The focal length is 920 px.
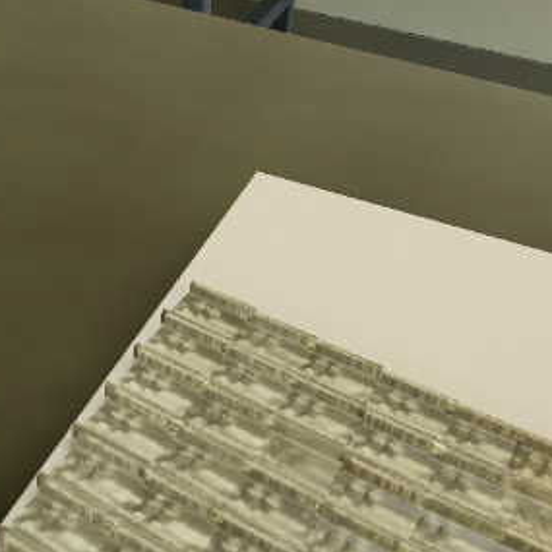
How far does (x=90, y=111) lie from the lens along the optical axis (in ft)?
1.09

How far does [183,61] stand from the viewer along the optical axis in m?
0.37

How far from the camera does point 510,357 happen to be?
21.2 cm

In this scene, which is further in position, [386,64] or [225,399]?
[386,64]

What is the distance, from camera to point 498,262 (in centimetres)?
24.1

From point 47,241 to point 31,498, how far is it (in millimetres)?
117

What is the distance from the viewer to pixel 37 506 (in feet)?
0.53

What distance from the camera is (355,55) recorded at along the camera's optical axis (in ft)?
1.29

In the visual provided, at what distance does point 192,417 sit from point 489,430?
60 mm

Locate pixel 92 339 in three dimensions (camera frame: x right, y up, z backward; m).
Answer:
(-0.048, -0.017, -0.237)

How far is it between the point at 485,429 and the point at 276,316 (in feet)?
0.17

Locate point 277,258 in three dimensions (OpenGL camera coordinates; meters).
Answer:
(0.000, 0.004, -0.232)

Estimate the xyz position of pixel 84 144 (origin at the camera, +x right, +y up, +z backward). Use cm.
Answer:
(-6.6, 4.5, -31.4)

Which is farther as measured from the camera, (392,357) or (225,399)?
(392,357)

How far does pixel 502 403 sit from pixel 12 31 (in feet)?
0.89

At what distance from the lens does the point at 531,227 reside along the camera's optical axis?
303 mm

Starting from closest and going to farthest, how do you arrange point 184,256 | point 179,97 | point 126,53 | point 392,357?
point 392,357
point 184,256
point 179,97
point 126,53

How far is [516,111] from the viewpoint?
1.208ft

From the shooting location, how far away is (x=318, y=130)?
1.112 feet

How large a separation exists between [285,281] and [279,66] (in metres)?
0.18

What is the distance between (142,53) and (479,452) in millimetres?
246

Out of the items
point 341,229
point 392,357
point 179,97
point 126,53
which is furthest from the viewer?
point 126,53

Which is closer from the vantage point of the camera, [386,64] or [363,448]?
[363,448]
